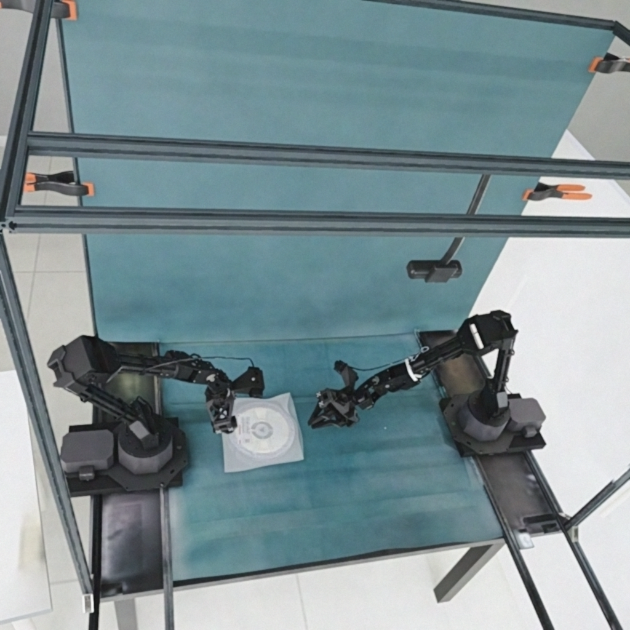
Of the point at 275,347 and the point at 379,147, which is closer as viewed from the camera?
the point at 379,147

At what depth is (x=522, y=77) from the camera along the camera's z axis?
4.584 feet

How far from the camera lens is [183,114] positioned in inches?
50.58

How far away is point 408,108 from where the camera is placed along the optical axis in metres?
1.392

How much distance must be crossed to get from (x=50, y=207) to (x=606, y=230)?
63.5 centimetres

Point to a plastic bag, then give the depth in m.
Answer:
[261,442], 1.591 m

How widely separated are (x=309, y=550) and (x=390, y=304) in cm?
80.1

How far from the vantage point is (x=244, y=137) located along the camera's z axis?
135.6 centimetres

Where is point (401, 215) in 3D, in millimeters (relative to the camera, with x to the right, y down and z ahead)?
(97, -112, 666)

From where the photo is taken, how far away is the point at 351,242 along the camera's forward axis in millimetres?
1664

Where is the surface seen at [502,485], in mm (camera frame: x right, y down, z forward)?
(522, 473, 1655)

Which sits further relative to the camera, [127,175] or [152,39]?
[127,175]

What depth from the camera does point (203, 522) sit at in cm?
142.7

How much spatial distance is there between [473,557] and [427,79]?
142.5 centimetres

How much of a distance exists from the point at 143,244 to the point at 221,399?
0.446 m

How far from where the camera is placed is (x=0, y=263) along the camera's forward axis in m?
0.584

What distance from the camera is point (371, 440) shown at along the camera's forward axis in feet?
5.503
